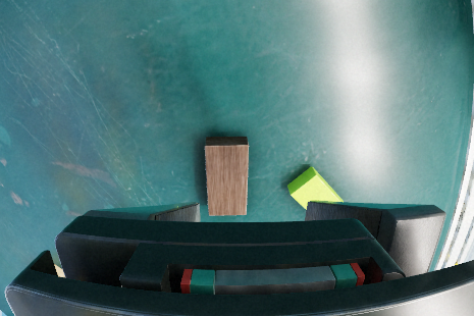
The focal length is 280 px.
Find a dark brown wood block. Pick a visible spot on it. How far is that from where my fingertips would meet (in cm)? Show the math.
Where the fingertips would meet: at (255, 213), depth ≈ 13.5 cm
Dark brown wood block: at (222, 189), depth ≈ 19.1 cm
Forward = object depth - fingertip depth = 19.1 - 13.5 = 5.6 cm
Right of the fingertips ≈ -1.9 cm
Down from the fingertips ≈ -0.5 cm
Straight-line distance = √(forward² + right² + down²) = √(5.6² + (-1.9)² + (-0.5)²) = 5.9 cm
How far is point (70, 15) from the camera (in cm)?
14.4
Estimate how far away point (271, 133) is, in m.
0.189
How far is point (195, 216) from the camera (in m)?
0.109
